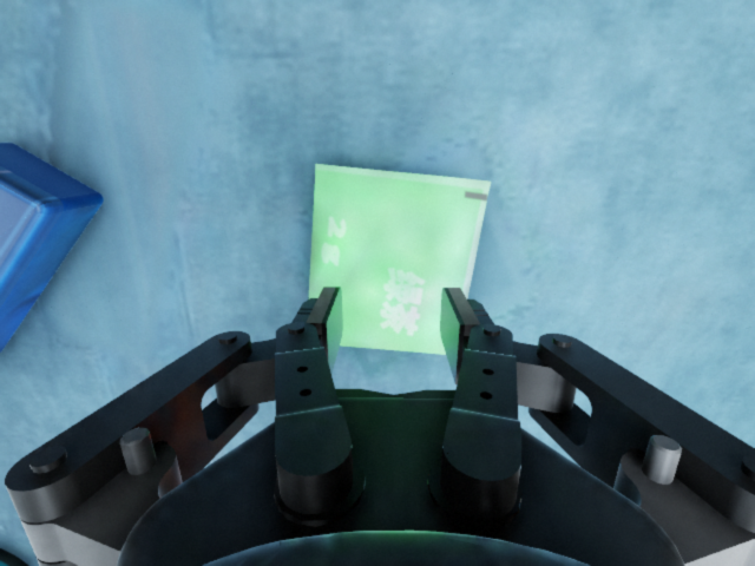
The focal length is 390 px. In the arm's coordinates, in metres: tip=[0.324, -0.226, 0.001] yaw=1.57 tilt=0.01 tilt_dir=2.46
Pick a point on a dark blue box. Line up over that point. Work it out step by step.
Dark blue box: pixel (39, 267)
Spot straight below the gripper: (390, 275)
Error right in the picture ≈ -0.176 m
Error up in the picture ≈ 0.008 m
Picture right, in the arm's axes = (cos(yaw), sin(yaw)) = (cos(1.57), sin(1.57)) = (0.001, 1.000)
Picture up, in the arm's axes = (-sin(yaw), cos(yaw)) = (-1.000, 0.001)
Move = error right × picture right + error up × picture up = -0.176 × (0.001, 1.000) + 0.008 × (-1.000, 0.001) = (-0.008, -0.176) m
Goal = tip + move = (0.324, -0.226) + (-0.008, -0.176) = (0.316, -0.402) m
Distance to move = √((-0.008)² + (-0.176)²) = 0.176 m
Already lined up (within 0.02 m)? 0.176 ≥ 0.02, so no
